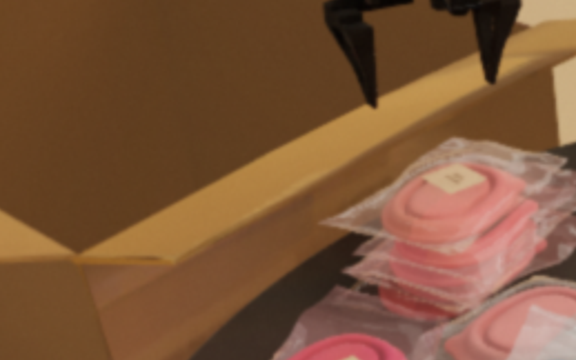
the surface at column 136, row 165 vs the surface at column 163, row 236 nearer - The surface at column 163, row 236.
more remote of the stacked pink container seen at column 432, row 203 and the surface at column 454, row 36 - The surface at column 454, row 36.
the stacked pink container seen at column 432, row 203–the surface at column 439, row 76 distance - 1.1 ft.
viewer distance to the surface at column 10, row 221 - 4.6 ft.
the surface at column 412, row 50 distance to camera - 6.2 ft.
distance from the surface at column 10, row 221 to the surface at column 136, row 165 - 3.0 ft.
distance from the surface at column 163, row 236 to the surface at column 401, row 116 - 0.9 ft.
